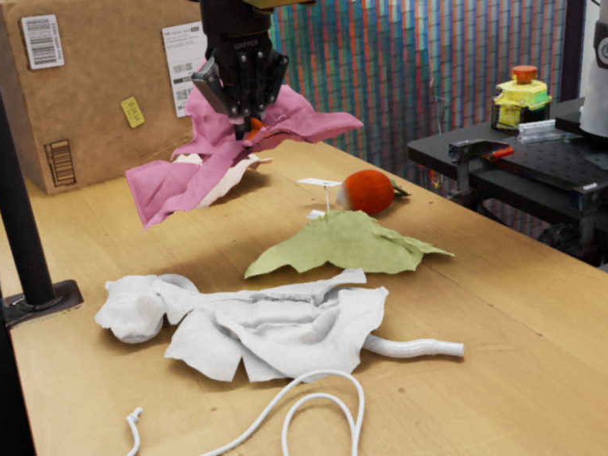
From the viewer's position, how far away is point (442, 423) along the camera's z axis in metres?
0.545

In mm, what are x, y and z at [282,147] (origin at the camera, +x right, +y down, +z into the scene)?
(-41, -150, 1271)

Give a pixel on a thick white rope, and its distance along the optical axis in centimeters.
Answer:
(389,347), 62.5 centimeters

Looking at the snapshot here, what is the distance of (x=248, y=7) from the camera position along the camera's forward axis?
697 millimetres

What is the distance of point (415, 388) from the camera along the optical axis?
588 millimetres

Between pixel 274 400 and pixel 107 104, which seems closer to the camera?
pixel 274 400

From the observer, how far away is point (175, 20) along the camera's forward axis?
3.787 feet

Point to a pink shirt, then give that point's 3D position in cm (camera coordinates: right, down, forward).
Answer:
(294, 112), at (-1.1, -13.8, 81.6)

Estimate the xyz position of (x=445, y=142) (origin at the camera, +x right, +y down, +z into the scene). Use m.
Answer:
(0.228, -0.139, 1.105)

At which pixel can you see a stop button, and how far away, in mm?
(522,104), 1072 mm

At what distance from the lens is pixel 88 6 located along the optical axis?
1.070 m

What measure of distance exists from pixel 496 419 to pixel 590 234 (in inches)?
13.35

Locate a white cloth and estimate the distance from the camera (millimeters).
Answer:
(302, 332), 626 millimeters

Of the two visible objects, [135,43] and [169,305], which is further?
[135,43]

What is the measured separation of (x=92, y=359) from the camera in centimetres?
67.1

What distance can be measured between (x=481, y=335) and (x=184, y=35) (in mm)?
765

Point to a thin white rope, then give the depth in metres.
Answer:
[355, 434], 0.528 metres

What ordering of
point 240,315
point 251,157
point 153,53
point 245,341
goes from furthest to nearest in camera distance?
point 153,53, point 251,157, point 240,315, point 245,341

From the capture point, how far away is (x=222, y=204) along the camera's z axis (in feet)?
3.374

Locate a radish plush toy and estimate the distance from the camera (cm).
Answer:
(355,189), 91.5 cm

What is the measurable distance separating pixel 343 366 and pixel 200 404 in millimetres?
131

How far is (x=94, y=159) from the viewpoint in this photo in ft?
3.782

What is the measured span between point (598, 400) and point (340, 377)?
0.695ft
